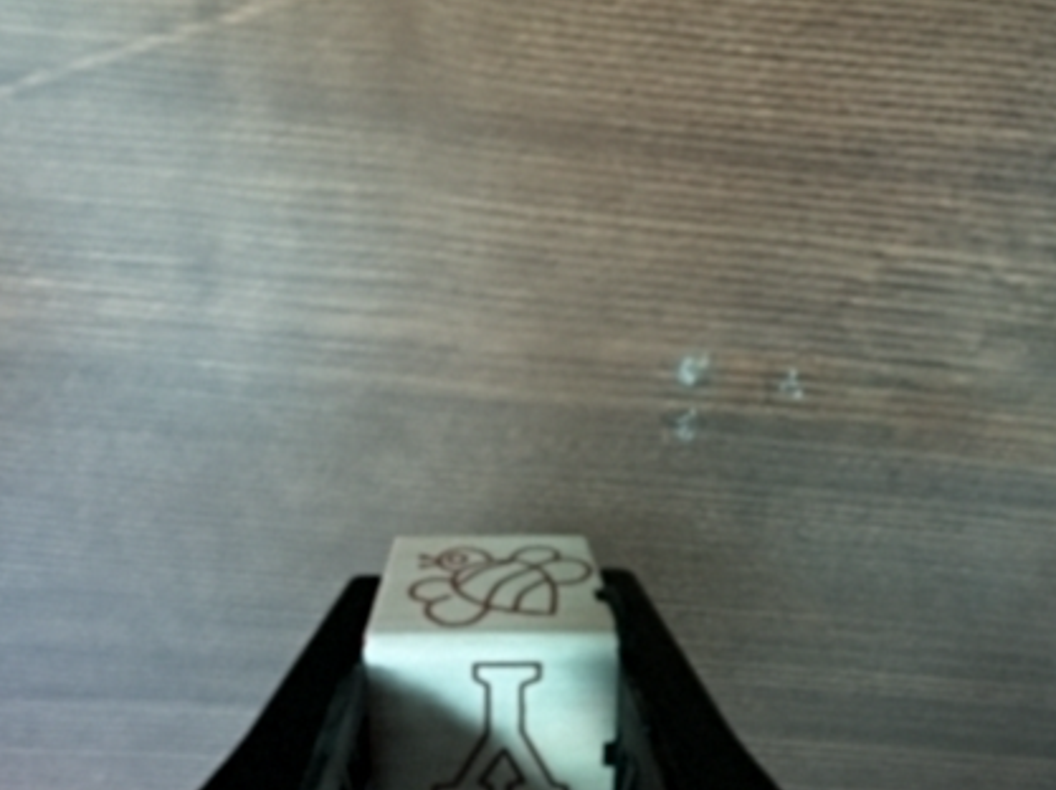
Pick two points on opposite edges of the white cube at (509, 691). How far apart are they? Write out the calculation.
Physical span ≈ 2.9 cm
Edge pixels: (365, 691), (617, 691)
Span in the image = 617 - 365 = 252 px
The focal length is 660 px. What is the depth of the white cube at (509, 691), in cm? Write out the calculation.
Distance from the camera = focal length · physical span / span in the image = 660 · 2.9 / 252 = 7.6 cm
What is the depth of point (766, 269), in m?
0.139
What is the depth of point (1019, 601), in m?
0.157
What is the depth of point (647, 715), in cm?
6.6
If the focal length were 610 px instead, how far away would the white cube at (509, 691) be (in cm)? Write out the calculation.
Distance from the camera = focal length · physical span / span in the image = 610 · 2.9 / 252 = 7.0 cm
